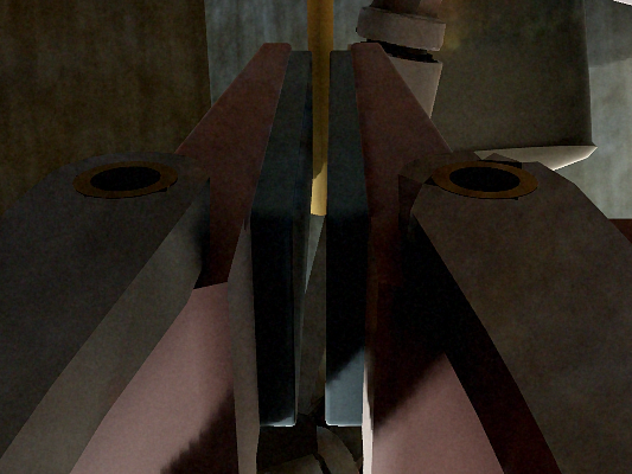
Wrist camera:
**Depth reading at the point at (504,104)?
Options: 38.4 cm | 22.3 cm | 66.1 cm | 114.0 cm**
114.0 cm

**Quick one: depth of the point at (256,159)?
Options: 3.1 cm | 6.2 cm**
6.2 cm

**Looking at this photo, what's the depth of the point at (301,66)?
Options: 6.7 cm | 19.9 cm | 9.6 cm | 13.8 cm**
9.6 cm

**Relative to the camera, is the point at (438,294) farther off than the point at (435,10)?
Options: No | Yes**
No

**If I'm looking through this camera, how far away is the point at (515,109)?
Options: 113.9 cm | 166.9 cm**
113.9 cm

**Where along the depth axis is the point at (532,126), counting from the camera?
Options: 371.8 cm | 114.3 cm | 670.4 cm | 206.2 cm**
114.3 cm

